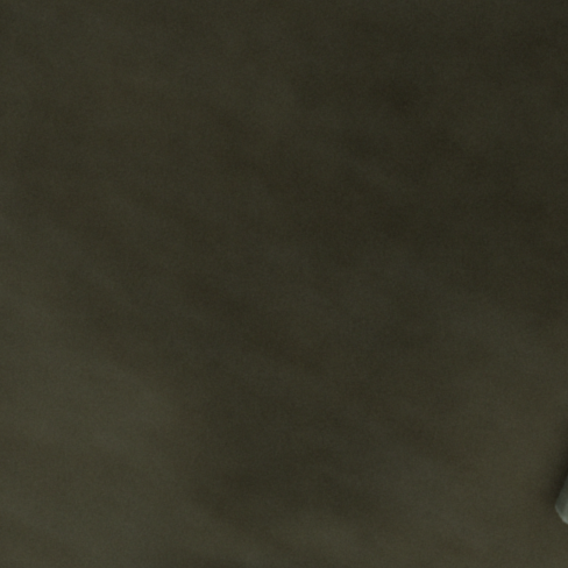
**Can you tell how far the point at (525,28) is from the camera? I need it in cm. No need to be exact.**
16 cm

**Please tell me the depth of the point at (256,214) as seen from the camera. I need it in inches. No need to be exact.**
6 in

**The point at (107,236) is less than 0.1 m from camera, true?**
no

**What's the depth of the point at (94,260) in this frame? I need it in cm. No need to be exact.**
16 cm

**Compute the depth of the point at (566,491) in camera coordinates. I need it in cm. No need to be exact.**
18 cm

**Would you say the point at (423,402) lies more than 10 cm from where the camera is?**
yes

